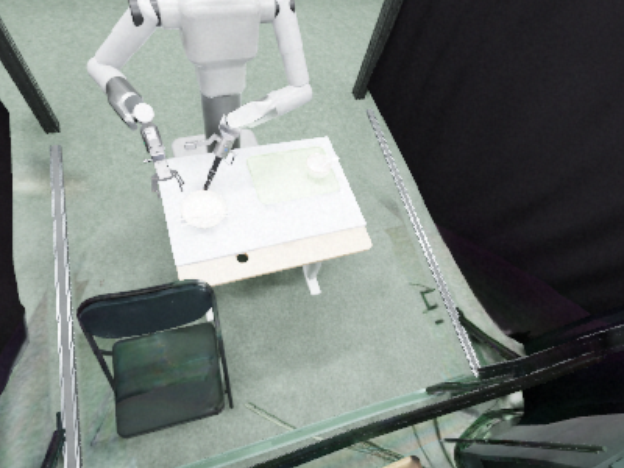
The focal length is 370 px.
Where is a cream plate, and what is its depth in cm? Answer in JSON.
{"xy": [209, 198], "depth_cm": 152.7}
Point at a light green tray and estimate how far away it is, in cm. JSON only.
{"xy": [287, 170], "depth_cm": 165.9}
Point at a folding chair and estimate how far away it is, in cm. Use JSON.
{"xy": [166, 390], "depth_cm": 138.3}
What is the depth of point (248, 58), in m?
1.353
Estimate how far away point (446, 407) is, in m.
1.233
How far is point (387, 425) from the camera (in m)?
1.179
